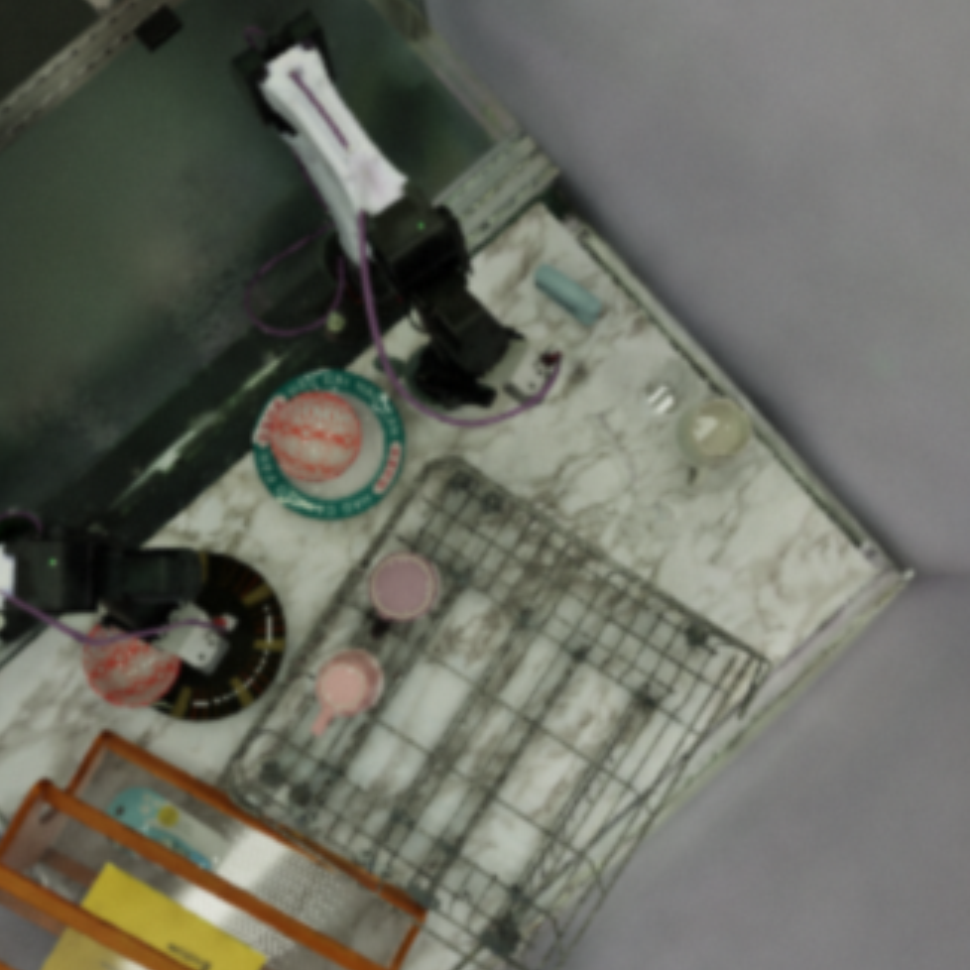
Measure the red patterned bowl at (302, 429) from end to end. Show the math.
Real size ≈ 11.7 cm
Edge pixels: (315, 392), (315, 481)
Size in pixels = 481 - 392 = 89 px
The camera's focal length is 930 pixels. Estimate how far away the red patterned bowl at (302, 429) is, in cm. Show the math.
Depth = focal length * real size / size in pixels = 930 * 11.7 / 89 = 122.3 cm
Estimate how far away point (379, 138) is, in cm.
131.2
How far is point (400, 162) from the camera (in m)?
1.311
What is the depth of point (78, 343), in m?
1.285
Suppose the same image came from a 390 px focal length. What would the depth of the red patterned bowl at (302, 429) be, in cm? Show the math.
Depth = focal length * real size / size in pixels = 390 * 11.7 / 89 = 51.3 cm
